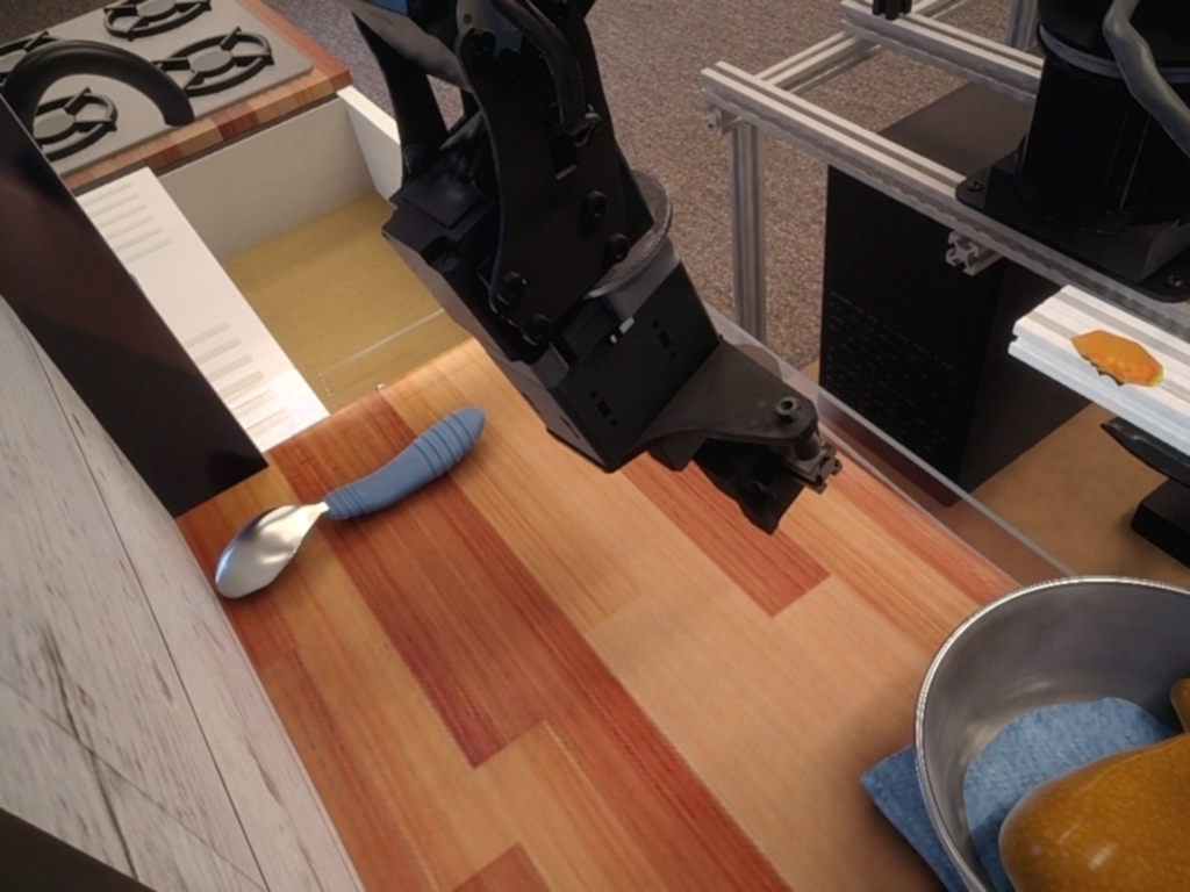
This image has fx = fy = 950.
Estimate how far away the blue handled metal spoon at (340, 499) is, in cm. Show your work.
Physical size ≈ 13.0 cm
Endpoints: (216, 578), (482, 411)
Size in the image = √((482 − 216)² + (578 − 411)²) = 314 px
Distance = focal length × physical size / size in the image = 950 × 13.0 / 314 = 39.3 cm
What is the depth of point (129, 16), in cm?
82.7
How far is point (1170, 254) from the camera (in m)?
0.442
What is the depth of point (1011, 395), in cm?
73.2
